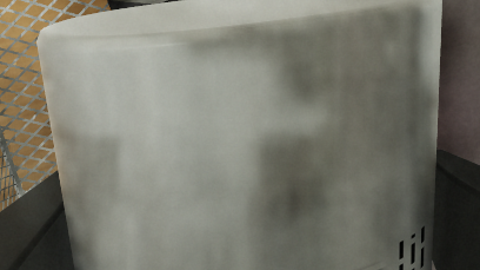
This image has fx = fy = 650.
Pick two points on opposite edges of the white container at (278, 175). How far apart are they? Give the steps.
Real size ~ 5.2 cm
Edge pixels: (58, 175), (435, 175)
Apparent size = 435 - 58 = 377 px
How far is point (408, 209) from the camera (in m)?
0.091
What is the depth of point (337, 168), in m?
0.082
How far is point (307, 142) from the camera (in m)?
0.080
